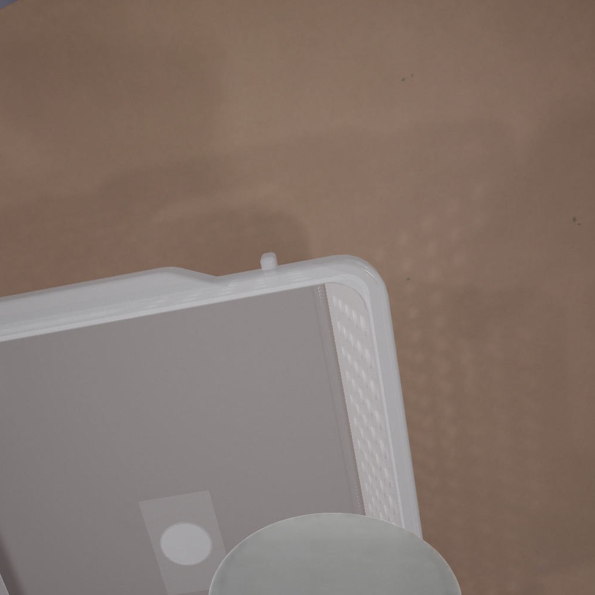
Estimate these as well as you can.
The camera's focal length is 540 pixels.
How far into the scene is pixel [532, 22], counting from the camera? 8.0 inches
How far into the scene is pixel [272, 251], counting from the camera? 8.9 inches
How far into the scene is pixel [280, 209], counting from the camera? 8.7 inches
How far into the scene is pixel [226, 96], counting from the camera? 8.2 inches
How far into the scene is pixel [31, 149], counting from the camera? 8.4 inches
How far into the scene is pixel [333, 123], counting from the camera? 8.3 inches
